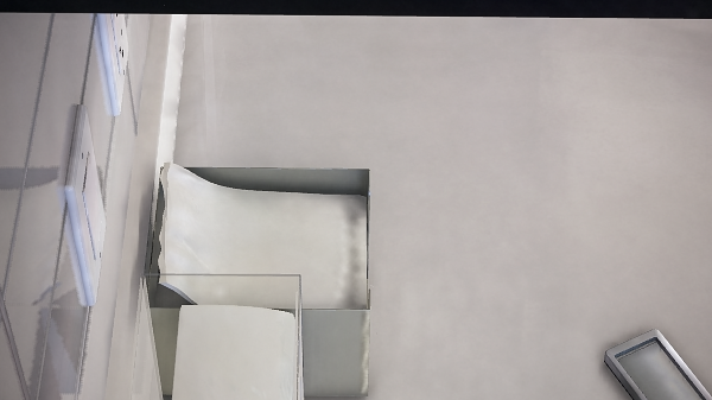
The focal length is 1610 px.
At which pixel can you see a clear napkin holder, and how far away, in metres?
[281, 296], 1.125 metres

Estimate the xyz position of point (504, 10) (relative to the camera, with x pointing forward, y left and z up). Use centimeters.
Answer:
(62.4, -5.8, 7.3)

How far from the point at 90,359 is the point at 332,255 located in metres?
0.233

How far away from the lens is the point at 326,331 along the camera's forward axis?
1.168 metres

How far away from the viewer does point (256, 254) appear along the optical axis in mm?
1202

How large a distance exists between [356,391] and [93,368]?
245 millimetres

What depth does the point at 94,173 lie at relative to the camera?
102.3cm

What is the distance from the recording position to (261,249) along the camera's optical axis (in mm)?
1206

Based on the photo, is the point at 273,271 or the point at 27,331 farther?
the point at 273,271

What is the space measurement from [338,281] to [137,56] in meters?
0.249

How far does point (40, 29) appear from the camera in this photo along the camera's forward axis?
87.3cm

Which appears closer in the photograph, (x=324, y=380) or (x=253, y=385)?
(x=253, y=385)

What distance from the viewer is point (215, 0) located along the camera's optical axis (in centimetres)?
62.1

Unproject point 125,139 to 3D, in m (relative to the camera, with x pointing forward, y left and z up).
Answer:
(1.205, 0.172, 0.045)

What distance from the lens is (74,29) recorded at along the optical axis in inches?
38.54

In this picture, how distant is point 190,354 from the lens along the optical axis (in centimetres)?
110.4

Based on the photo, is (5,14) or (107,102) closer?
(5,14)

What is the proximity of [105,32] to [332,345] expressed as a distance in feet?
0.935
